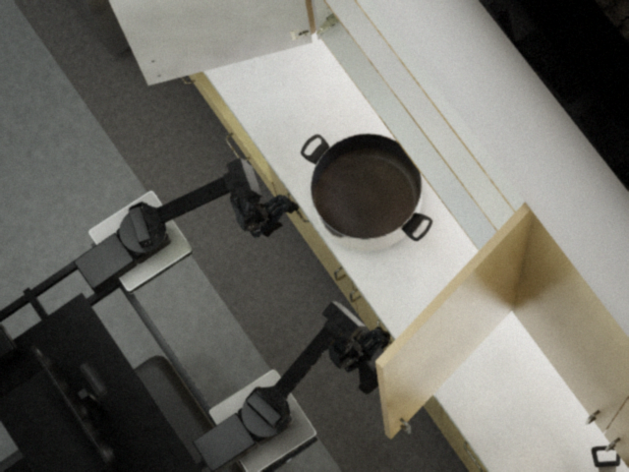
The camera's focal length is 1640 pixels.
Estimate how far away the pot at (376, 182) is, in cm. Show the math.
Actual size ≈ 31.8 cm
Edges: (354, 134), (381, 248)
Size in pixels = √((381 - 354)² + (248 - 134)²) = 117 px
Distance = focal length · actual size / size in pixels = 1640 · 31.8 / 117 = 445.7 cm
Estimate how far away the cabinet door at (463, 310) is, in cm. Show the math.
Actual size ≈ 50.4 cm
Edges: (382, 410), (528, 232)
Size in pixels = √((528 - 382)² + (410 - 232)²) = 230 px
Distance = focal length · actual size / size in pixels = 1640 · 50.4 / 230 = 359.4 cm
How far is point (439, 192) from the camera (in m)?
4.174
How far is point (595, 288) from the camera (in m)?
3.135
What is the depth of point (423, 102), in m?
3.918
